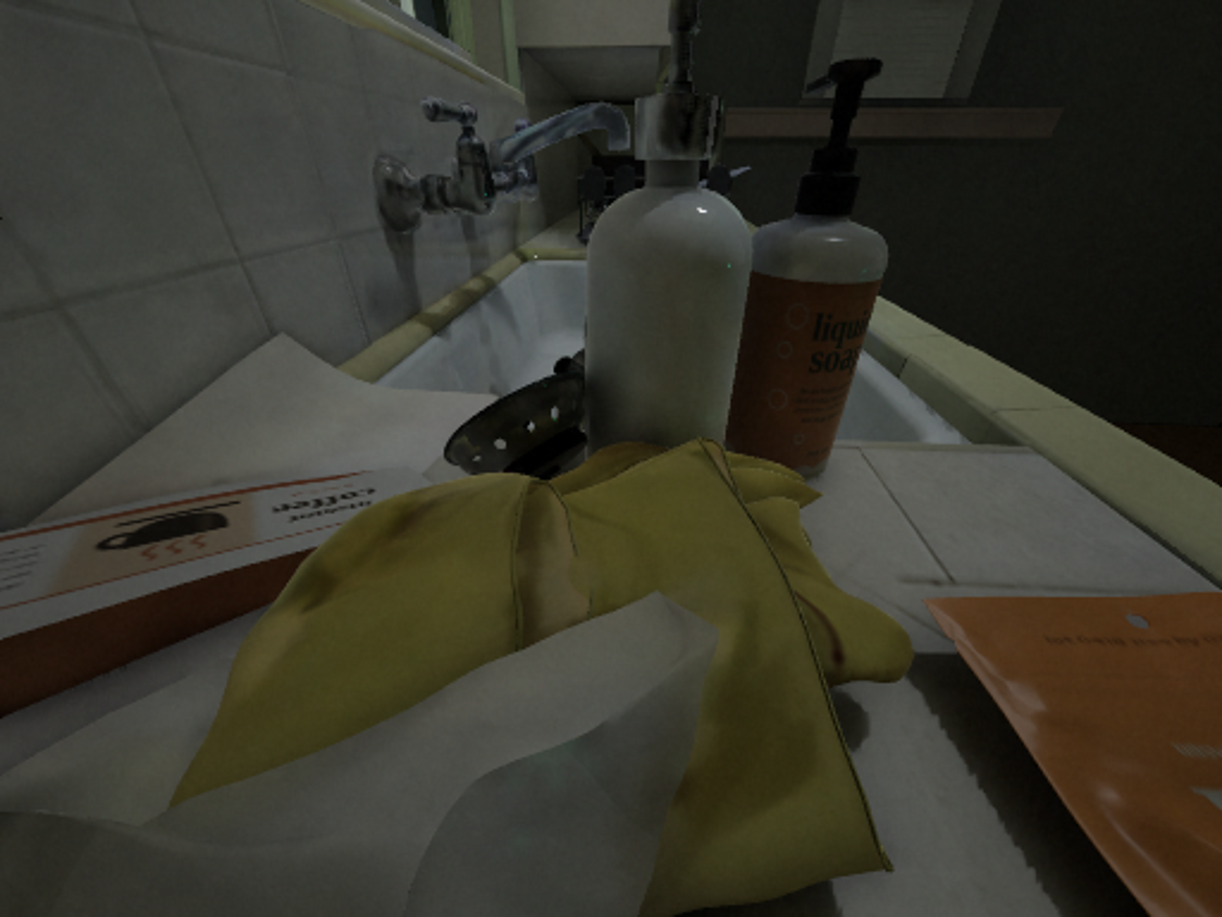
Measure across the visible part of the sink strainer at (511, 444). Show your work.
True size ≈ 6.5 cm
Opposite edges: (460, 470), (584, 408)
Apparent size = √((584 - 460)² + (470 - 408)²) = 139 px
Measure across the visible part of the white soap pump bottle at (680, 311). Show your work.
True size ≈ 6.7 cm
Opposite edges: (587, 309), (744, 313)
Apparent size = √((744 - 587)² + (313 - 309)²) = 157 px
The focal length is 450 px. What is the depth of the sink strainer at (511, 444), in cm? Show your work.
Depth = focal length × true size / apparent size = 450 × 6.5 / 139 = 21.0 cm
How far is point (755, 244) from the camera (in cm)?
20.7
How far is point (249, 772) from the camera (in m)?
0.089
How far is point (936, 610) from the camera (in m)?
0.150
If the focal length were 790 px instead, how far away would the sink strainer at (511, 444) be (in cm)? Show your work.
Depth = focal length × true size / apparent size = 790 × 6.5 / 139 = 36.9 cm
